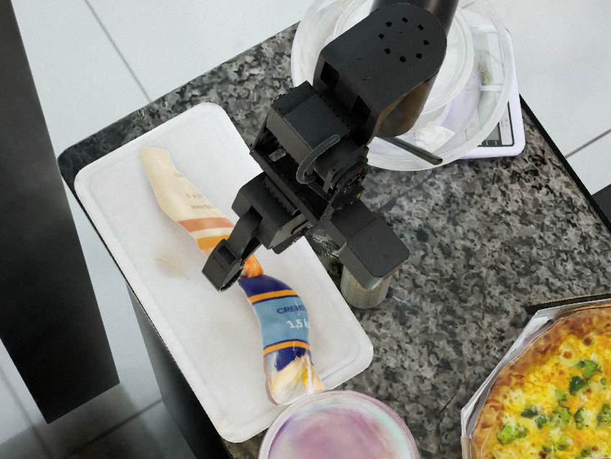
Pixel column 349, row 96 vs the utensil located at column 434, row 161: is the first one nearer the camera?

yes

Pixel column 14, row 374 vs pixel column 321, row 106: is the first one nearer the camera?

no

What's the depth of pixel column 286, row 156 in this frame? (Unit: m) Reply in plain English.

Seen from the camera, pixel column 286, row 156 lies at a depth of 1.43 m.

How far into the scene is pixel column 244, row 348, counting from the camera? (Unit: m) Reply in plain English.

In this image, the depth of pixel column 244, row 348 is roughly 1.58 m.

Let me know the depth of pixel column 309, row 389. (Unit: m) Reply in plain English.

As far as I can tell, pixel column 309, row 389 is 1.54 m from the camera.

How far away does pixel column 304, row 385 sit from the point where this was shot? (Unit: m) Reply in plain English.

The photo places pixel column 304, row 385 at a depth of 1.53 m.

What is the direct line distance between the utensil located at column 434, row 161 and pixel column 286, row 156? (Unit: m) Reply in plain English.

From the utensil located at column 434, row 161 to pixel column 286, row 156 it is 0.27 m.

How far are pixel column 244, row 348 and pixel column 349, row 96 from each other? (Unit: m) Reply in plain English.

The distance of pixel column 244, row 348 from pixel column 349, row 96 is about 0.36 m.

